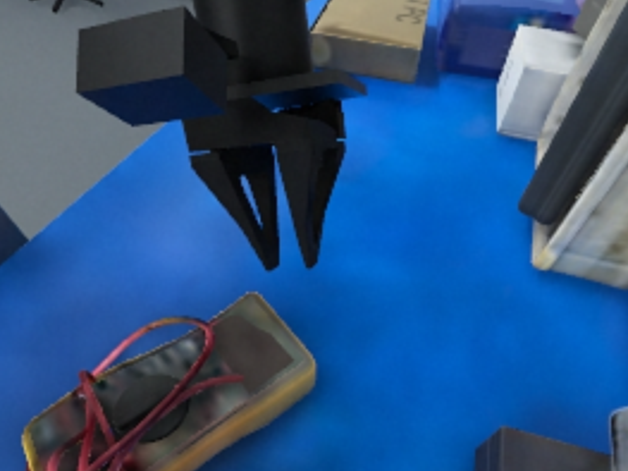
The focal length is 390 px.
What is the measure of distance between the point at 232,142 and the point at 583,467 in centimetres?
26.8

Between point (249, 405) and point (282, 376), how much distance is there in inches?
1.10

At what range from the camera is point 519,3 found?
607mm

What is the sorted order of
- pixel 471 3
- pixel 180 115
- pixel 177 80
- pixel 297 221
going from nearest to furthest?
1. pixel 177 80
2. pixel 180 115
3. pixel 297 221
4. pixel 471 3

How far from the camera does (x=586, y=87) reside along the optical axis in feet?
1.012

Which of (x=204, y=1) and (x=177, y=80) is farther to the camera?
(x=204, y=1)

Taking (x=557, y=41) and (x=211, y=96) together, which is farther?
(x=557, y=41)

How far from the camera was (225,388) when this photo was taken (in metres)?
0.247

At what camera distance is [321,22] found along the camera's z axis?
660 millimetres

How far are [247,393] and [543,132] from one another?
49.1 centimetres

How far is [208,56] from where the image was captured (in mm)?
151

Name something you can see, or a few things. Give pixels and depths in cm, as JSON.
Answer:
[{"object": "tan cardboard box", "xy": [349, 29], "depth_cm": 64.5}, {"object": "blue box", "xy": [471, 15], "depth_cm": 61.1}, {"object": "small white box", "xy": [540, 75], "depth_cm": 48.4}, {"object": "yellow multimeter", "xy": [263, 383], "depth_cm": 24.8}]

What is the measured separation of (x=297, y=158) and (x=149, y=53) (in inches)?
3.18

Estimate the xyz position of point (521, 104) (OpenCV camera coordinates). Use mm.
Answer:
(270, -160, 510)

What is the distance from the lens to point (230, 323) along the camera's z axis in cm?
28.2

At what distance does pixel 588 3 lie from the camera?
0.545 meters

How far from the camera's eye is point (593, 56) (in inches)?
17.29

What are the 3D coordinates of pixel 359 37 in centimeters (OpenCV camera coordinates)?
(7.5, -27.8, 62.7)
